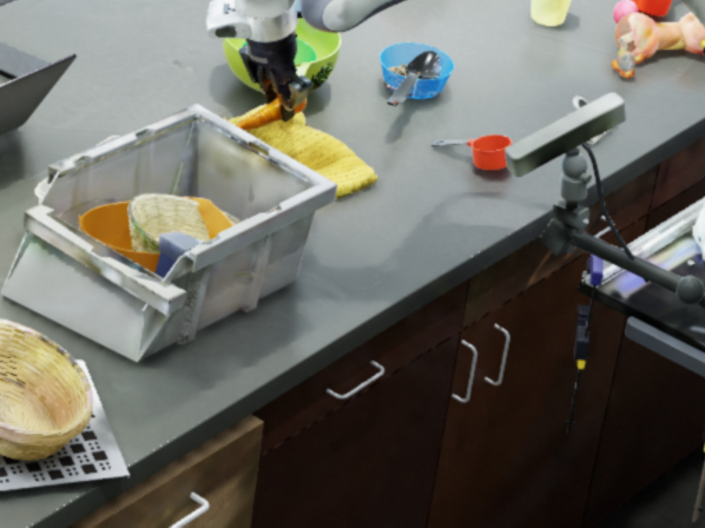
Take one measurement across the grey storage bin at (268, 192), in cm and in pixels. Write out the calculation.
True span ≈ 35.8 cm
Edges: (48, 173), (279, 288)
Span in the image = √((279 - 48)² + (288 - 173)²) = 258 px
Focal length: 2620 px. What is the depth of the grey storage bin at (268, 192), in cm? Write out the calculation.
Depth = focal length · true span / span in the image = 2620 · 35.8 / 258 = 363.6 cm
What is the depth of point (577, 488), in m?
4.479
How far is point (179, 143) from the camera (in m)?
3.689
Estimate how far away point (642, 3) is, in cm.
444.1
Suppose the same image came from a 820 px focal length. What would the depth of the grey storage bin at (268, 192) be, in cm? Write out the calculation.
Depth = focal length · true span / span in the image = 820 · 35.8 / 258 = 113.8 cm
